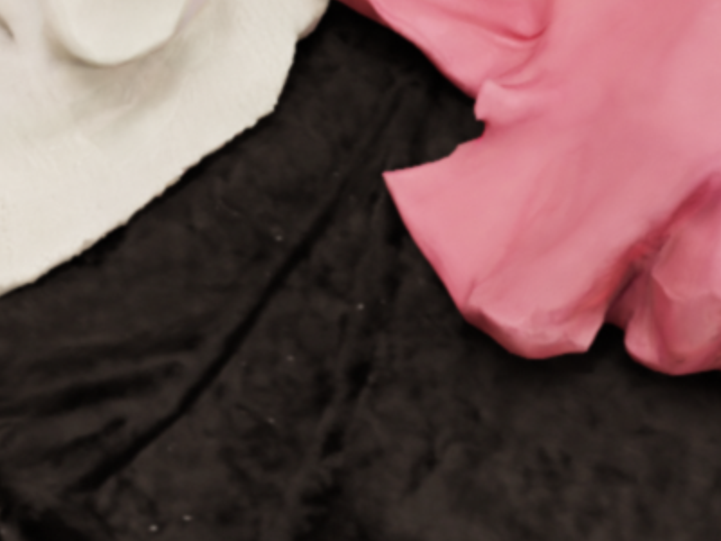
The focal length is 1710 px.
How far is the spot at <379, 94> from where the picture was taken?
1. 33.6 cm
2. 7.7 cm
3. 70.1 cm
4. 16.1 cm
3.
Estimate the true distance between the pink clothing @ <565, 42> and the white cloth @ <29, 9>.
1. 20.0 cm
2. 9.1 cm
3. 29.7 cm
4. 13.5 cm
1.
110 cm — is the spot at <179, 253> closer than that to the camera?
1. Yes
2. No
1.
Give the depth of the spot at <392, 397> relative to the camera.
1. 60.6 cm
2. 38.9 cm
1.
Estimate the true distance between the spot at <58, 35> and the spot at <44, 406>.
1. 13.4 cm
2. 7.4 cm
1.
